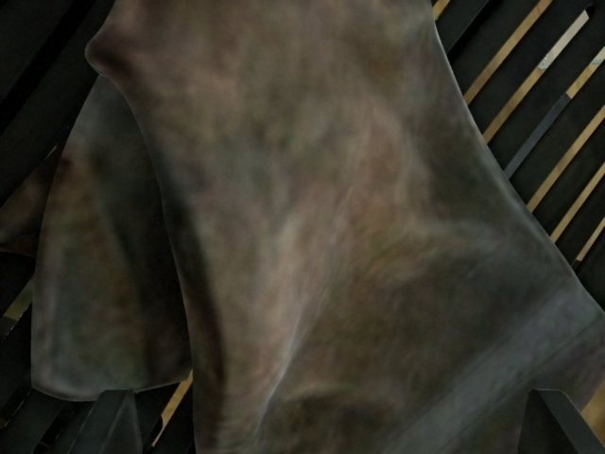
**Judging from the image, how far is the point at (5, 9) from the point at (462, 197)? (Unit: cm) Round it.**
Somewhere around 25 centimeters.

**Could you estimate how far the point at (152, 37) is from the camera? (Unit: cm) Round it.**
Its depth is about 14 centimeters.

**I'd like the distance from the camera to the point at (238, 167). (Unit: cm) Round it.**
I'd estimate 14 centimeters.

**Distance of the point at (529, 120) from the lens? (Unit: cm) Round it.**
Roughly 30 centimeters.

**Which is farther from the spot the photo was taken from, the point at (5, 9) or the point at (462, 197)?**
Probably the point at (462, 197).

